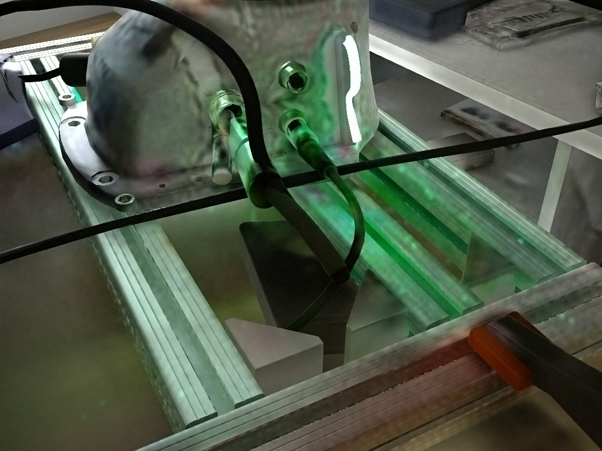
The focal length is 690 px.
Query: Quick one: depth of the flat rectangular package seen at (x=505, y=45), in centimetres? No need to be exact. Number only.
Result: 98
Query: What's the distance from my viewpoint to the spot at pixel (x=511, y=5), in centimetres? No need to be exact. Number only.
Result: 104
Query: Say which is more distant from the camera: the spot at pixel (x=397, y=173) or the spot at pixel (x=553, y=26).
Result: spot at pixel (x=553, y=26)
